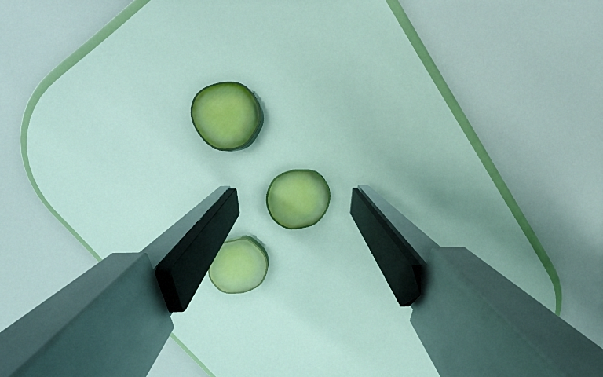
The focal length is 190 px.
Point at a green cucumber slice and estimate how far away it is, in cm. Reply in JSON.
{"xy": [300, 188], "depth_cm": 9.6}
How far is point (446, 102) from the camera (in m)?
0.097
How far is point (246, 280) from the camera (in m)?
0.100
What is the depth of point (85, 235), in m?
0.100
